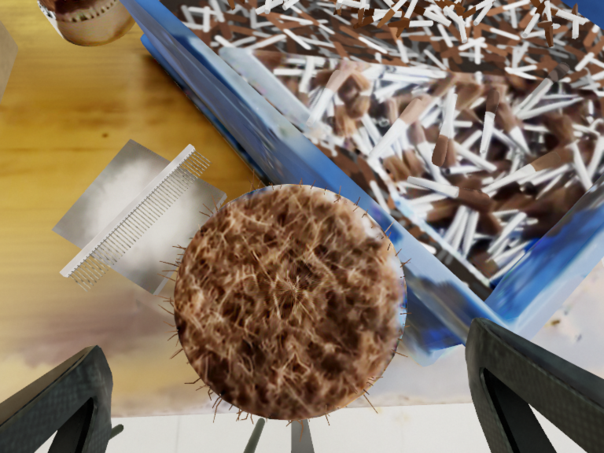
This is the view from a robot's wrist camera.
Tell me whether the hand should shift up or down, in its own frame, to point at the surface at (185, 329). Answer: down
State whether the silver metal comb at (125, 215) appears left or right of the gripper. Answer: left
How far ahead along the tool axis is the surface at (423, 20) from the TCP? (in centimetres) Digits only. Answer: 24.8
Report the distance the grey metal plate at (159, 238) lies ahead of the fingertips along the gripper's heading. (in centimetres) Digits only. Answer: 20.6
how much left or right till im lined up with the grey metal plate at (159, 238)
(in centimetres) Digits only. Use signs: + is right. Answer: -10.3
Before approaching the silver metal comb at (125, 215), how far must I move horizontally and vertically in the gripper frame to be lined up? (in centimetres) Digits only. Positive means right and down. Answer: (-13.1, 6.2)
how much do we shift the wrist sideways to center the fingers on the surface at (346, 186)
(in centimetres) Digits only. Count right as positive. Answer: 3.5
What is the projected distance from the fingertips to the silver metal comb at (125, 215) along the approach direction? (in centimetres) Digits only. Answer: 21.7
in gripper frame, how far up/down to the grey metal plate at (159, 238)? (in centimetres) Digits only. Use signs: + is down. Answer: 8.0
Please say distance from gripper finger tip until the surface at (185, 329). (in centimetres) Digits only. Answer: 4.9
